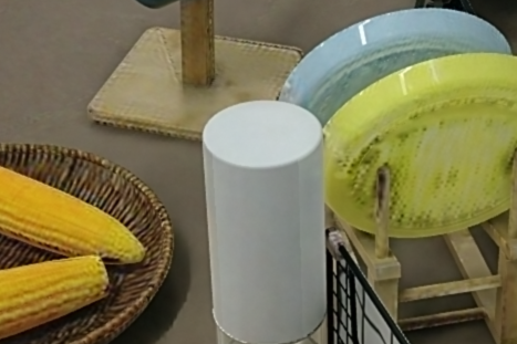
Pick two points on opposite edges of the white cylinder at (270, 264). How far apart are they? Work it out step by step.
Physical span ≈ 6.1 cm
Opposite edges: (210, 267), (325, 263)
Span in pixels = √((325 − 210)² + (267 − 263)²) = 115 px
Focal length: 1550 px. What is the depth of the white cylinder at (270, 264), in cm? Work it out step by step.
Distance from the camera = focal length × physical span / span in pixels = 1550 × 6.1 / 115 = 82.2 cm
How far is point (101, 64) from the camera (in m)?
1.49
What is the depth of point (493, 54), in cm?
101.0
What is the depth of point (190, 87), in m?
1.43
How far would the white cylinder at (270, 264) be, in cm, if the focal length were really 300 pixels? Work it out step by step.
Distance from the camera = focal length × physical span / span in pixels = 300 × 6.1 / 115 = 15.9 cm
